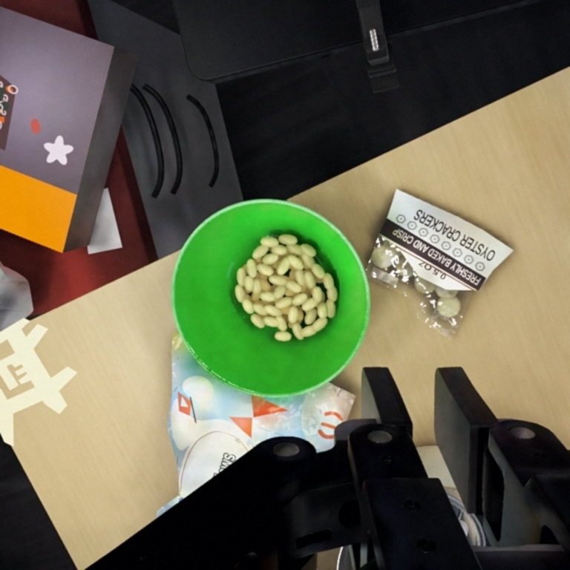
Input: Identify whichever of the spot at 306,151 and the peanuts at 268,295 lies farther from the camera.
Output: the spot at 306,151
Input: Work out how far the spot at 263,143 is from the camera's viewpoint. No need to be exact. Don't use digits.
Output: one hundred thirty-one centimetres
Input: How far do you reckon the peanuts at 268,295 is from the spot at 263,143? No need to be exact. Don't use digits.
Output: eighty-three centimetres
